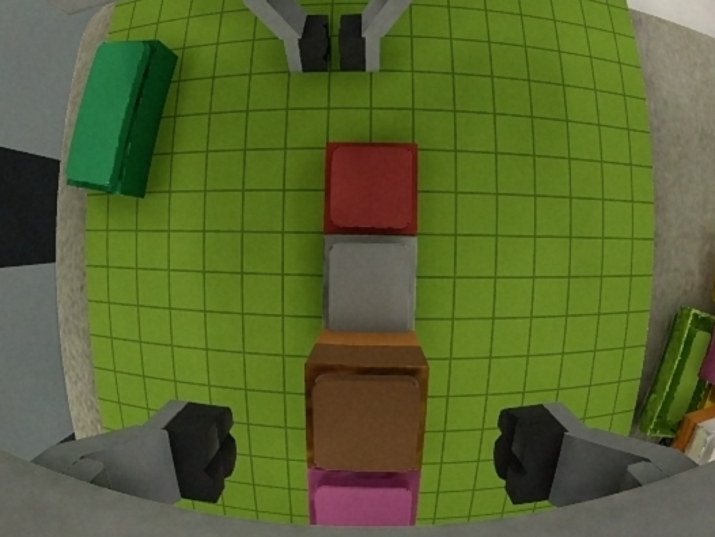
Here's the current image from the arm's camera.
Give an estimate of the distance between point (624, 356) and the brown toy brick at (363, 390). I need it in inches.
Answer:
5.1 inches
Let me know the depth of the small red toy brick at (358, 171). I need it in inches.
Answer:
5.1 inches
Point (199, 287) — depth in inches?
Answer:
6.0 inches
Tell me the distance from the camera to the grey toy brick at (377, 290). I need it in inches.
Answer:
5.2 inches
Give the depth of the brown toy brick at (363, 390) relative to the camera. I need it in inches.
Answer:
3.8 inches
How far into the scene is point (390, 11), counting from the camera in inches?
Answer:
4.4 inches
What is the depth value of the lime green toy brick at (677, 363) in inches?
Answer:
6.0 inches
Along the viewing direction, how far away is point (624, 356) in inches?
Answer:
5.9 inches
